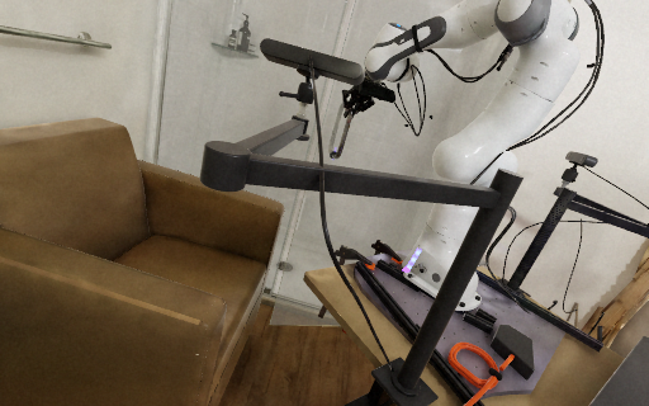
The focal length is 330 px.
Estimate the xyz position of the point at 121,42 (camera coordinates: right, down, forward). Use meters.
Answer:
(-0.775, -0.611, 1.274)

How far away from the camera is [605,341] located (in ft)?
4.727

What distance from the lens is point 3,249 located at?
0.709 meters

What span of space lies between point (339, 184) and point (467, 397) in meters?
0.490

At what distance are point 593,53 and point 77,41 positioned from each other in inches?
68.09

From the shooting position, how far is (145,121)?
1.573m

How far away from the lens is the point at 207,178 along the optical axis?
283 mm

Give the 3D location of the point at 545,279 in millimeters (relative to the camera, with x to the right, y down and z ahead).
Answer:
(1013, 351, 1532)

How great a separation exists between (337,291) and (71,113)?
108.5 cm

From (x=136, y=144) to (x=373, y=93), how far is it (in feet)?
3.736

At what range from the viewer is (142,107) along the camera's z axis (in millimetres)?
1523

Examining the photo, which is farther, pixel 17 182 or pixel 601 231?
pixel 601 231

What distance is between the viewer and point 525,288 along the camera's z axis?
155.6 cm

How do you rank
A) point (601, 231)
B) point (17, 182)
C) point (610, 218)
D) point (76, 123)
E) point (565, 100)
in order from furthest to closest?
point (601, 231)
point (565, 100)
point (76, 123)
point (610, 218)
point (17, 182)

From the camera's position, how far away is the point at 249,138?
35.9cm

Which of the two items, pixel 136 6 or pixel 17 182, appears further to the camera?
pixel 136 6

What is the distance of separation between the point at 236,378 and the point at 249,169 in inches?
54.36

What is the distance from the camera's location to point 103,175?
1088 mm

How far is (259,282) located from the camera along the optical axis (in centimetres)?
128.5

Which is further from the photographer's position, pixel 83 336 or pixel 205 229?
pixel 205 229

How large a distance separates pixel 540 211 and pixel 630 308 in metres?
0.538

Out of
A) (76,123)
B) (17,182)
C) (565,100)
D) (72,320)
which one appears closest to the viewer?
(72,320)

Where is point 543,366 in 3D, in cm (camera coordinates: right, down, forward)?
(48.7, 36.2, 74.4)
